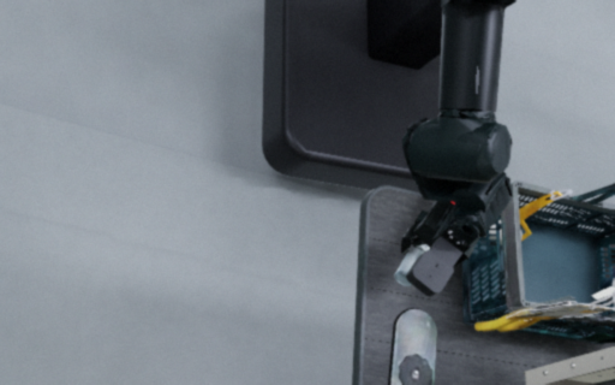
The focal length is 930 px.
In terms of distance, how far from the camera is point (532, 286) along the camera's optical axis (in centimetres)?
159.3

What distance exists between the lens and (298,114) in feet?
6.802

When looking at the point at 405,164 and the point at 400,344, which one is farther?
the point at 405,164

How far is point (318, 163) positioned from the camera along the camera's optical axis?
207.9 cm

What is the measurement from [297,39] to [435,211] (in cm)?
90.9

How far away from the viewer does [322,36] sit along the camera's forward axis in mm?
2166

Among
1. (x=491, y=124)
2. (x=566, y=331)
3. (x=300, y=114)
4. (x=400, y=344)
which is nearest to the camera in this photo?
(x=491, y=124)

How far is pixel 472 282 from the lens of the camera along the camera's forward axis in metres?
1.519

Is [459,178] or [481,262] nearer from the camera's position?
[459,178]

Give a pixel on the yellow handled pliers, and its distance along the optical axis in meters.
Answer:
(561, 304), 1.178 meters

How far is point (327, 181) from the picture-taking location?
2191mm

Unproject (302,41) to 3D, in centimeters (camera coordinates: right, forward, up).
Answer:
(-1.2, 213.6, 34.5)

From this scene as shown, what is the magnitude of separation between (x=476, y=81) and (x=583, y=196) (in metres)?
0.438

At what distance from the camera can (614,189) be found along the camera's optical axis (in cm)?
145.8

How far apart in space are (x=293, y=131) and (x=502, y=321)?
0.891m

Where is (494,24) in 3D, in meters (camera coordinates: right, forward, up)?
(0.233, 1.165, 0.209)

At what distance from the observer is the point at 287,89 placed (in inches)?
82.03

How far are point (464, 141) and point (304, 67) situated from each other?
100.0cm
